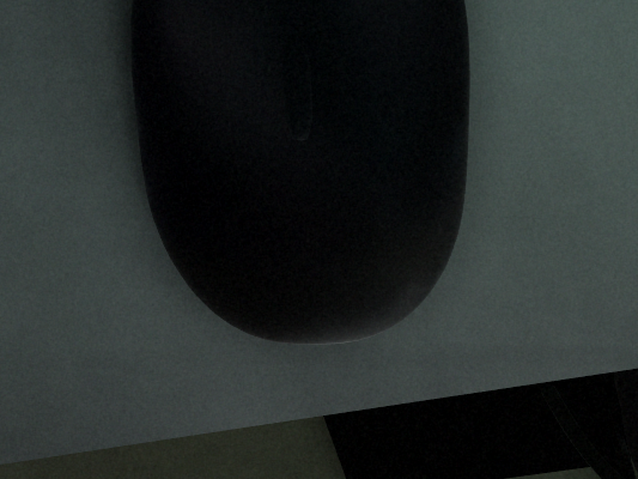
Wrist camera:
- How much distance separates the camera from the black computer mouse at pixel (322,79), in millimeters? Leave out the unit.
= 166
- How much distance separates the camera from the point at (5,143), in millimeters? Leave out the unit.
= 208
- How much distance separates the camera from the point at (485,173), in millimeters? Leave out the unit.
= 215
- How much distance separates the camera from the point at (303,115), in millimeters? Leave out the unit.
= 166
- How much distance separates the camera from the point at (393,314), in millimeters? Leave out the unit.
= 212
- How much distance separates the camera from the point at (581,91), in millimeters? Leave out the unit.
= 201
